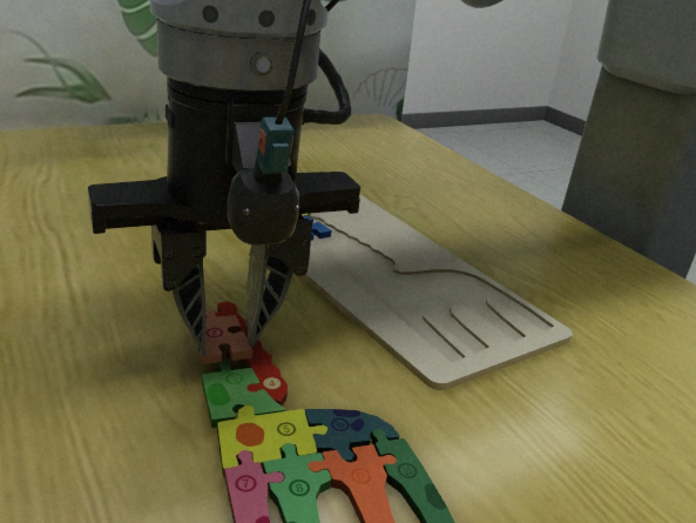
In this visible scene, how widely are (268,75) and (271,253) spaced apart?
4.25 inches

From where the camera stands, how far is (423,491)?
327 millimetres

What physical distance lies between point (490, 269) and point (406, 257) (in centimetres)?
7.3

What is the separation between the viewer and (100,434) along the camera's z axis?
13.54 inches

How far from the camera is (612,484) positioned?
1.165ft

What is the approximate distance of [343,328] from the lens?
456 mm

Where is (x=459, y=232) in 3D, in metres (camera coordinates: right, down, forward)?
(0.105, -0.028, 0.618)

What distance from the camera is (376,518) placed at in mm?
309

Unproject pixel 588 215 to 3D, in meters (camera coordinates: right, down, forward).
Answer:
(0.263, -0.050, 0.719)

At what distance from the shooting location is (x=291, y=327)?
0.450 m

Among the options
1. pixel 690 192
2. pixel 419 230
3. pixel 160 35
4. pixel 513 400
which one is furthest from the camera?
pixel 690 192

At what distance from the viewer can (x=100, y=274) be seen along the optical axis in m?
0.483

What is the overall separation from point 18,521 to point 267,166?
0.197 m

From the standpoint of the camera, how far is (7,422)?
0.343 metres

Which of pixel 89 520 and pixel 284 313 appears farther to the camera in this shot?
pixel 284 313

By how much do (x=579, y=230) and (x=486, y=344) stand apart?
258 mm

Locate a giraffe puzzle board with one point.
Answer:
(382, 281)

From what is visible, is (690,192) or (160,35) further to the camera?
(690,192)
